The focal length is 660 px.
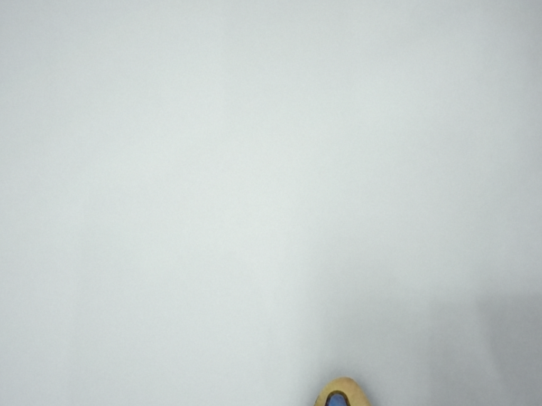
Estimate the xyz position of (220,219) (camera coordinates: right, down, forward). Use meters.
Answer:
(-0.009, 0.003, 0.115)

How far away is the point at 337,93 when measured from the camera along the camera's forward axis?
0.124m

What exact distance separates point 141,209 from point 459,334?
2.26 inches

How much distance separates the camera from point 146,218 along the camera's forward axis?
0.115m

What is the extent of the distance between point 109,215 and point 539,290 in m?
0.074

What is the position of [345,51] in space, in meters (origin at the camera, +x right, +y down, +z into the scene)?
(0.014, -0.029, 0.128)

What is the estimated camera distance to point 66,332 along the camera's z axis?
108 millimetres

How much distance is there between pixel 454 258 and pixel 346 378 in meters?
0.029

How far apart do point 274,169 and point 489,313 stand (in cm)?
4.4

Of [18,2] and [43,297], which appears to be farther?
[18,2]

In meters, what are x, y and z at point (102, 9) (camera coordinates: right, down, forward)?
(-0.033, -0.038, 0.132)

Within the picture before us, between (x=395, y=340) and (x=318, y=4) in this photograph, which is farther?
(x=318, y=4)

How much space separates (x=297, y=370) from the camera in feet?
0.346

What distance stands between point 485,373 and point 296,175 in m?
0.045

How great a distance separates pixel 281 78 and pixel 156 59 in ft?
0.079

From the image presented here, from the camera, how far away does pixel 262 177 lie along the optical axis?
0.118m

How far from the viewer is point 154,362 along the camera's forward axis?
0.106m

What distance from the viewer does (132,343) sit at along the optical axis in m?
0.107

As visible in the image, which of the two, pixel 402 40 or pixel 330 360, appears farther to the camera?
pixel 402 40

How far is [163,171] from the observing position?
0.118 metres

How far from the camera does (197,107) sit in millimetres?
123
